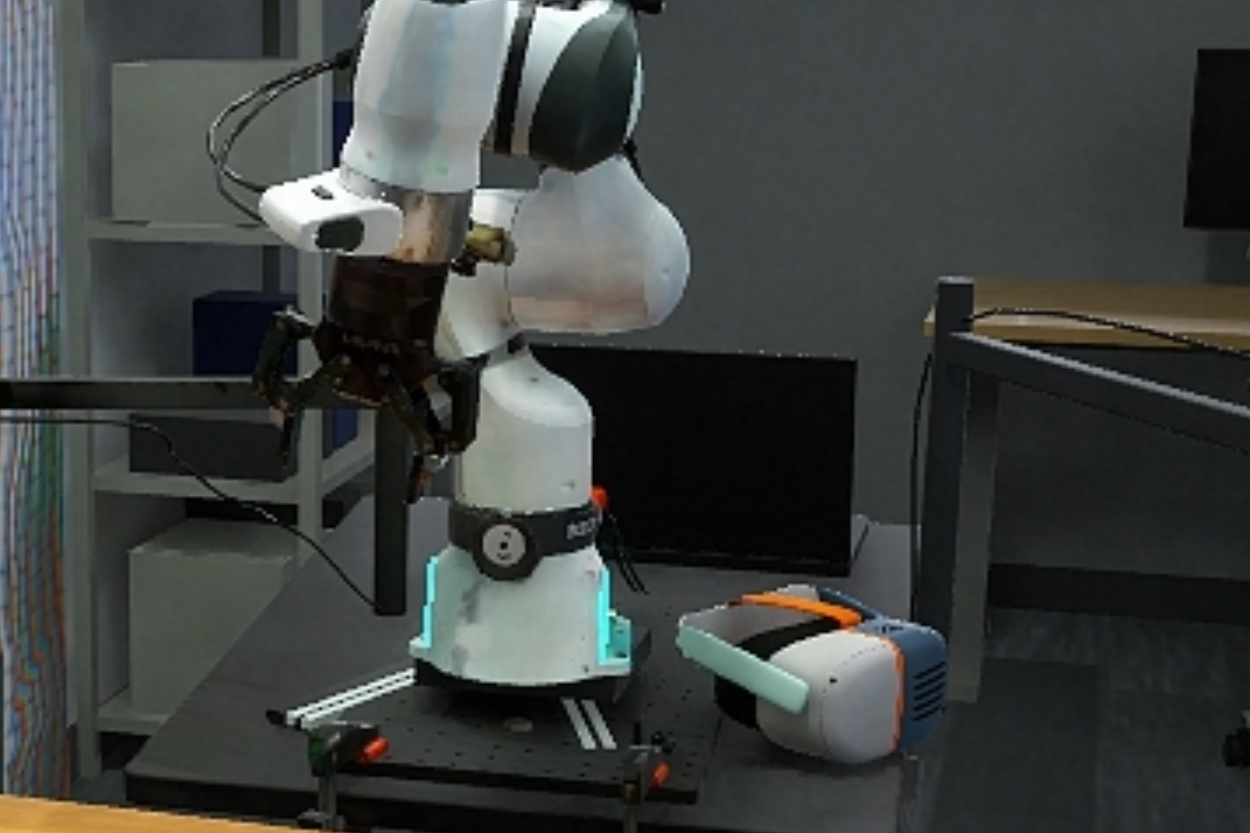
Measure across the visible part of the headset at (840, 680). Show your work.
Real span ≈ 22.1 cm
Edges: (683, 618), (938, 720)
Apparent span = √((938 − 683)² + (720 − 618)²) = 275 px
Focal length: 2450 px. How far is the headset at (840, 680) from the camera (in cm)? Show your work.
Distance from the camera = focal length × real span ÷ apparent span = 2450 × 22.1 ÷ 275 = 196.9 cm
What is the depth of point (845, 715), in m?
1.919
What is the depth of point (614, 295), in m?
1.890
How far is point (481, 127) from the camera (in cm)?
152.1
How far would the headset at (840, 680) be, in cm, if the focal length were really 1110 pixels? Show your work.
Distance from the camera = focal length × real span ÷ apparent span = 1110 × 22.1 ÷ 275 = 89.2 cm
